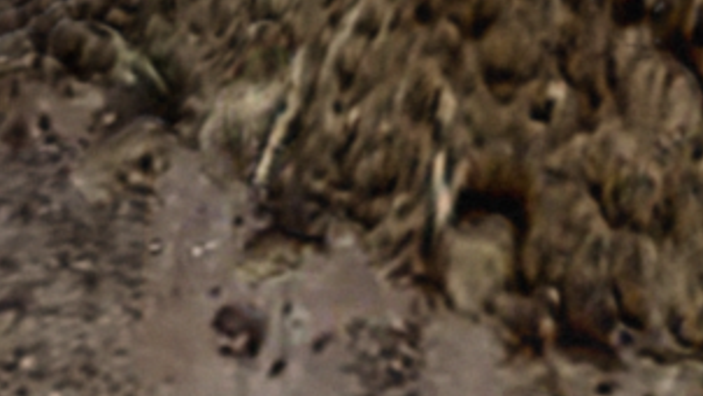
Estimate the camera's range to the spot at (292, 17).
The depth is 15.7 cm.
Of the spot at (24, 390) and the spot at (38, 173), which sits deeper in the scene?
The farther one is the spot at (38, 173).
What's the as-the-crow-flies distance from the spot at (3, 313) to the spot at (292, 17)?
approx 5.9 cm
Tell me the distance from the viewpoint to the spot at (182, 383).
The spot at (182, 383) sits about 13.5 cm away.
